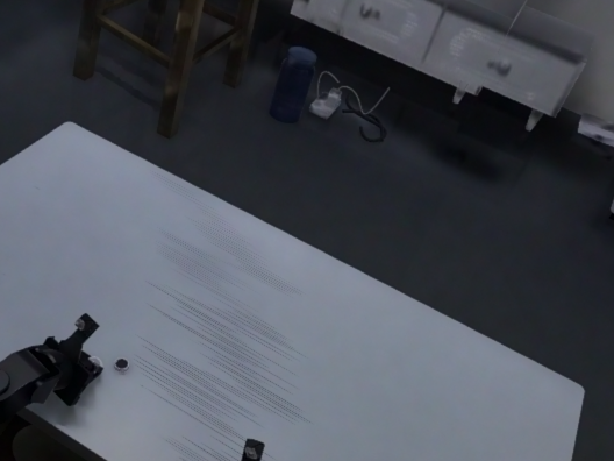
what length is the dark blue flask
29 cm.

From this photo, how wide is the dark blue flask?
Close to 12 cm.

